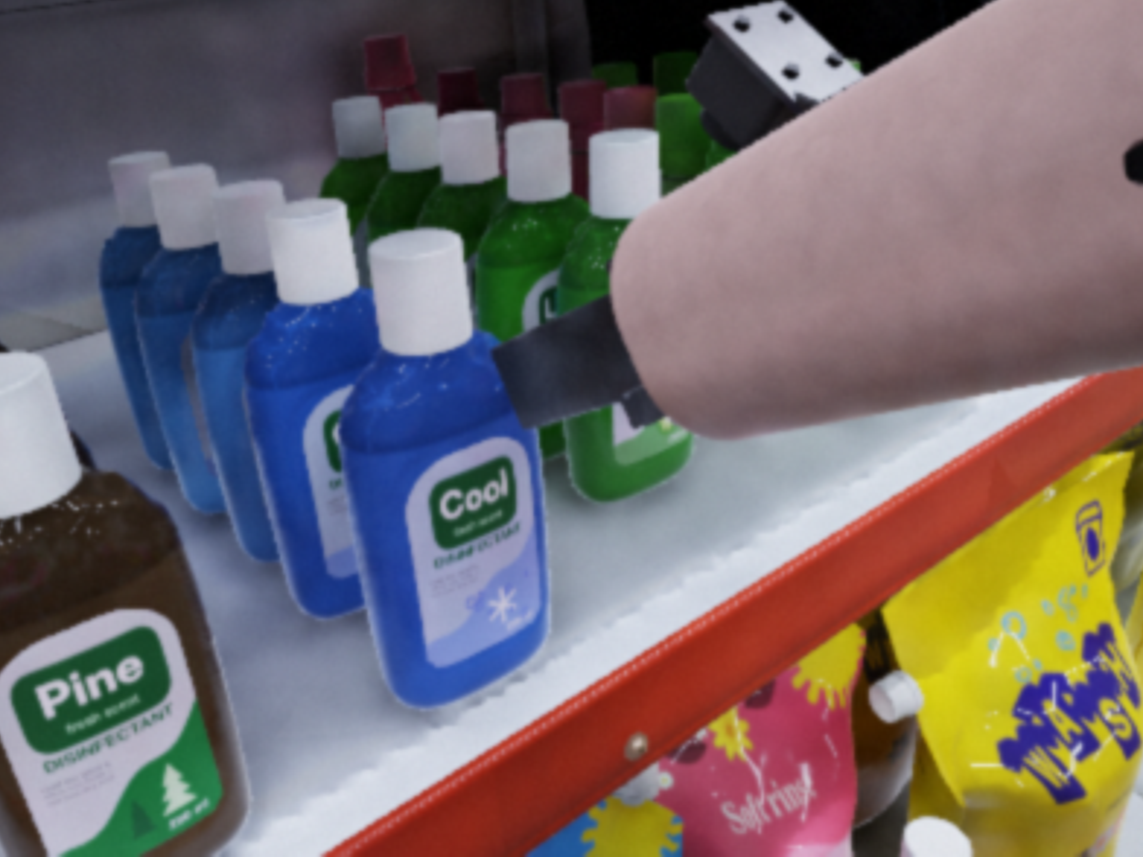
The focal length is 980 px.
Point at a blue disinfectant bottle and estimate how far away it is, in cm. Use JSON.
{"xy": [418, 517], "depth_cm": 32.3}
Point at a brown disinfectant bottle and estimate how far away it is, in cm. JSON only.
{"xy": [36, 663], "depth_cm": 25.4}
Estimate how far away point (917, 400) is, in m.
0.147
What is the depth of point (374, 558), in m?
0.330
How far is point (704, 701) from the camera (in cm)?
38.3
